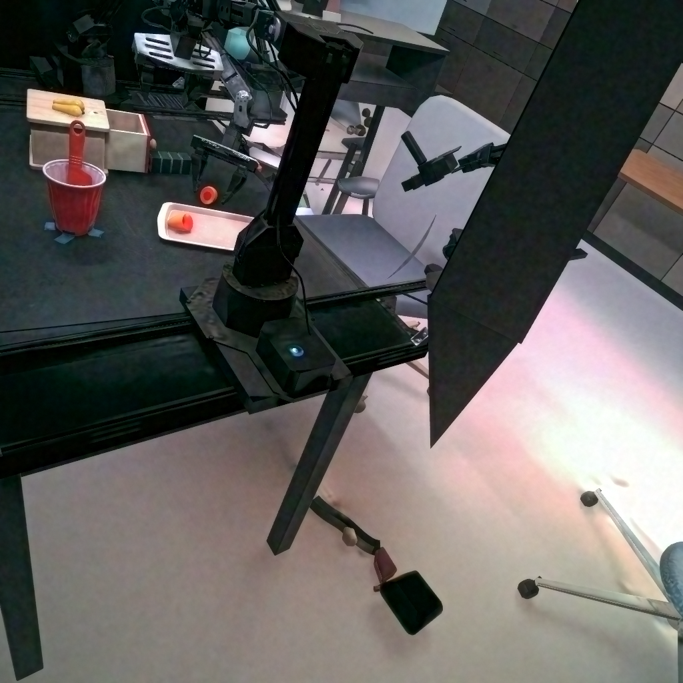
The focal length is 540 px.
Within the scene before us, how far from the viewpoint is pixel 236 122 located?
1.180 metres

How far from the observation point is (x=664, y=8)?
2.129 ft

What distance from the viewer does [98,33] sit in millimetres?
1314

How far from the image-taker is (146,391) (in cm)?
77.8

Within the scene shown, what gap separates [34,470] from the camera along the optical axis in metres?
0.727

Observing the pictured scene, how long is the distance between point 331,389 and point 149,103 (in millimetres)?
1167

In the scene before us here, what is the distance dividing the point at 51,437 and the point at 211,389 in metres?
0.228

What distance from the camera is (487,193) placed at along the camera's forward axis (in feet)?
2.302

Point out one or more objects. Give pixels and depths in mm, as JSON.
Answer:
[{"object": "red plastic party cup", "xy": [77, 217], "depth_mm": 964}, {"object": "red knife", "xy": [77, 144], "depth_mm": 970}]

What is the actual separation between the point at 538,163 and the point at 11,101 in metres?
1.254

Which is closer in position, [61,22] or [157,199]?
[157,199]

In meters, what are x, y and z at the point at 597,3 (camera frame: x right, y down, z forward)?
(0.275, -0.362, 0.578)

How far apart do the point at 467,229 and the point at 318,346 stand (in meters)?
0.276

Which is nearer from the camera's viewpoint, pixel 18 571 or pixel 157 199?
pixel 18 571

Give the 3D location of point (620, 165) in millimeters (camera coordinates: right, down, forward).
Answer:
(444, -280, 857)

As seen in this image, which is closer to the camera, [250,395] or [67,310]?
[250,395]

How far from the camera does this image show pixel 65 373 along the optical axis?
75.9 centimetres

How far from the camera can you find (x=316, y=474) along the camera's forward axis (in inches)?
48.90
